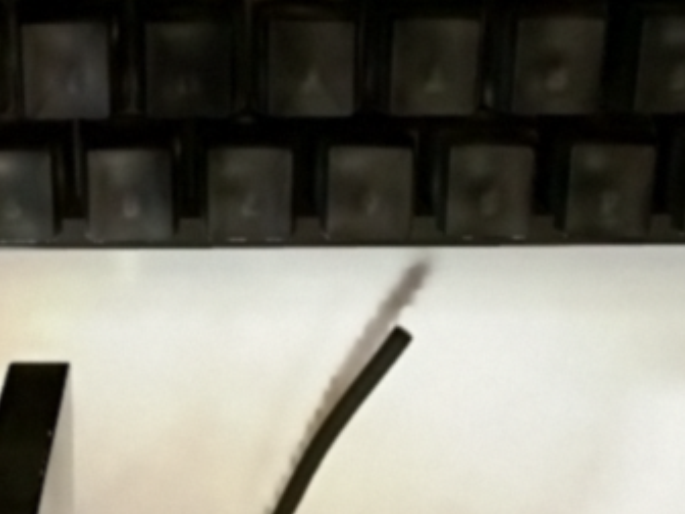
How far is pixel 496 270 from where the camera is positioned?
0.250 metres

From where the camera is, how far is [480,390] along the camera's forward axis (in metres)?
0.259

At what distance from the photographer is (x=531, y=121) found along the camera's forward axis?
20.9cm

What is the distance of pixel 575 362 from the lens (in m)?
0.259

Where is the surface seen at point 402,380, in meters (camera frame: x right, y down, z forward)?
(0.012, 0.025, 0.256)

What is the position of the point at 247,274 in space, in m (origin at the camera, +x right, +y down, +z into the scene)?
(-0.018, 0.003, 0.245)

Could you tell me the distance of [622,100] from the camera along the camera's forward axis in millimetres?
207

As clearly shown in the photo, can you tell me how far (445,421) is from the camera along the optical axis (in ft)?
0.855

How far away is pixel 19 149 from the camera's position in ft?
0.641

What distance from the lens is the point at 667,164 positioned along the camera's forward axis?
8.35 inches

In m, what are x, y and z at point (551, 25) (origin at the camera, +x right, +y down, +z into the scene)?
(0.031, -0.035, 0.200)

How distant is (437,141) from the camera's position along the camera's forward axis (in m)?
0.206
